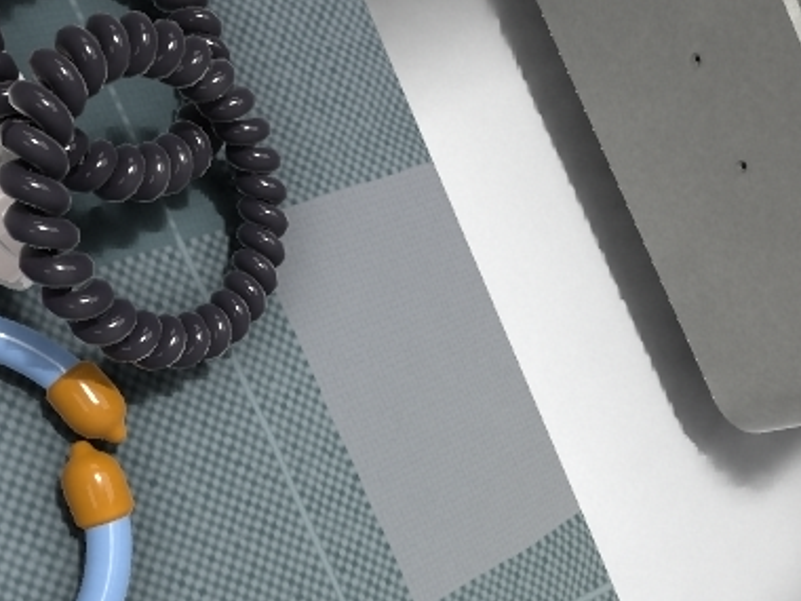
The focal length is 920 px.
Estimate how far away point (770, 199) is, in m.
0.640
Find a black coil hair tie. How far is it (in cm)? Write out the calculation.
Position in the image: (104, 51)
Edge pixels: (78, 25), (208, 360)
Size in pixels = √((208 − 78)² + (360 − 25)²) = 359 px
Physical size ≈ 4.9 cm
Distance = focal length × physical size ÷ size in pixels = 920 × 4.9 ÷ 359 = 12.6 cm
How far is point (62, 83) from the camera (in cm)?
11.6
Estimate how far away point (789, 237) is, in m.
0.641
